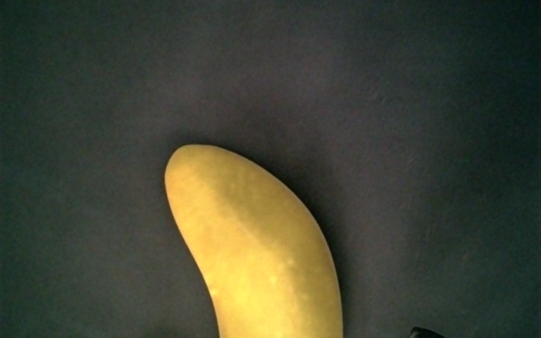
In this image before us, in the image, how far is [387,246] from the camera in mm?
159

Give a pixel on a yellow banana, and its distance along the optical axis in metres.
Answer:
(229, 209), 0.127 metres

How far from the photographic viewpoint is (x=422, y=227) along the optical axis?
6.19 inches

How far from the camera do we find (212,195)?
128 mm

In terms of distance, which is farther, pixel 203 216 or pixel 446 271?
pixel 446 271

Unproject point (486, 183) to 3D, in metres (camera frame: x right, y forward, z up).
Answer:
(0.053, 0.154, -0.004)

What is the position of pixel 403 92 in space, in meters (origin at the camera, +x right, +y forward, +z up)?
(0.031, 0.146, 0.018)

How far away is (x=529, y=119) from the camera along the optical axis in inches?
5.86

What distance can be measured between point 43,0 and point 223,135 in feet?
0.162

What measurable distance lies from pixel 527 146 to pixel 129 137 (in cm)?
9.5

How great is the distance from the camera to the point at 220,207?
0.127 meters

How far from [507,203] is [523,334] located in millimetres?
39

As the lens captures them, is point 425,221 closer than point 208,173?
No

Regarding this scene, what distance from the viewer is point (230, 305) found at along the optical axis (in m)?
0.131

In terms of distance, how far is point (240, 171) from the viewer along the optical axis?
5.20 inches

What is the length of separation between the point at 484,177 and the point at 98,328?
10.5 centimetres

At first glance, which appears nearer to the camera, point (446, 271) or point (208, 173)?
point (208, 173)

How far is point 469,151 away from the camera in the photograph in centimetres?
15.1
